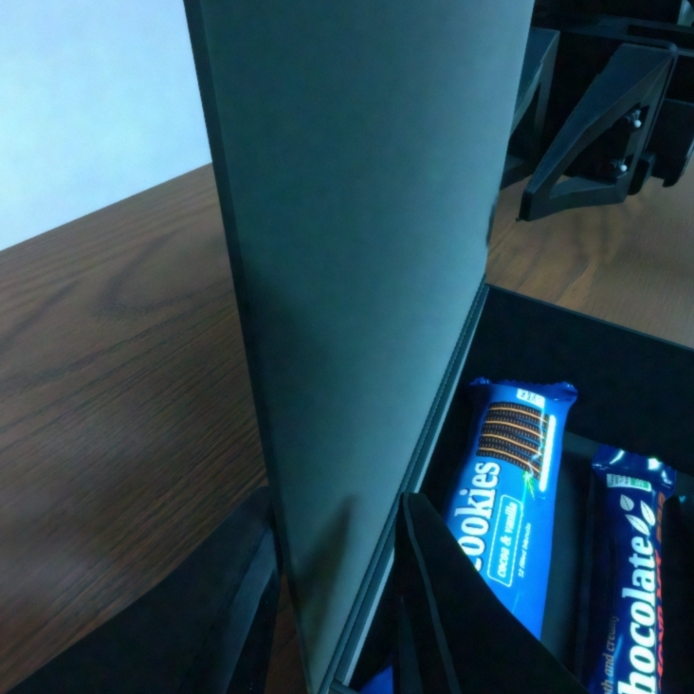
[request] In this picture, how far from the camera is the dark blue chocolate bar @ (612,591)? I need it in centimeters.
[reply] 21.7 centimeters, roughly.
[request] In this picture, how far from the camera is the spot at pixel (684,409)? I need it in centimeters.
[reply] 26.4 centimeters, roughly.
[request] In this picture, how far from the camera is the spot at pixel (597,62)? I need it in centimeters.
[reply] 22.8 centimeters, roughly.
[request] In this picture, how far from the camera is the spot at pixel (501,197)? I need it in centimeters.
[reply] 51.1 centimeters, roughly.
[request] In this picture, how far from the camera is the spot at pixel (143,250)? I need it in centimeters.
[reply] 39.1 centimeters, roughly.
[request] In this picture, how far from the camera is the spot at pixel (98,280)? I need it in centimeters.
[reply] 36.2 centimeters, roughly.
